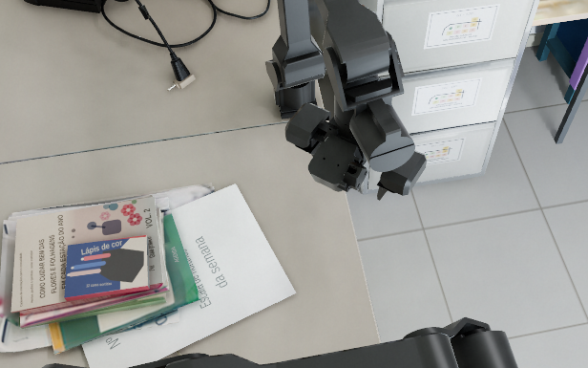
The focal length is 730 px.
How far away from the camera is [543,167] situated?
9.091 feet

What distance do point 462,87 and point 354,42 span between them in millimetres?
1557

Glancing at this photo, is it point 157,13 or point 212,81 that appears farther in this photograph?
point 157,13

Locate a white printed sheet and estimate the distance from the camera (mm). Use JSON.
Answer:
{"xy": [240, 269], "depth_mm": 1100}

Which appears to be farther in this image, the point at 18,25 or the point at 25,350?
the point at 18,25

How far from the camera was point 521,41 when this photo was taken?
2.14 meters

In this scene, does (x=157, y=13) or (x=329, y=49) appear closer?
(x=329, y=49)

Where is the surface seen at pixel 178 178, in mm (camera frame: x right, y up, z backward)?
(-186, 10, -1196)

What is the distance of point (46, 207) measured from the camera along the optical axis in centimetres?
117.2

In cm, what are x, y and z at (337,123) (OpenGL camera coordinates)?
(5.4, 7.5, -90.8)

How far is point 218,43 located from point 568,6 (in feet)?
4.41

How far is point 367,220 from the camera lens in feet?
8.77

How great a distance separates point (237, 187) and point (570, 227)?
1.82 m

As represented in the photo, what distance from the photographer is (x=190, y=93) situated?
129.2cm

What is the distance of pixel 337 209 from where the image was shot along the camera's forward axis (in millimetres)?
1155

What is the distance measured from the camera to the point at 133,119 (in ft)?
4.15

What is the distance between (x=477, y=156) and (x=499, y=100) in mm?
312

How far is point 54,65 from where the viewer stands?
1.34m
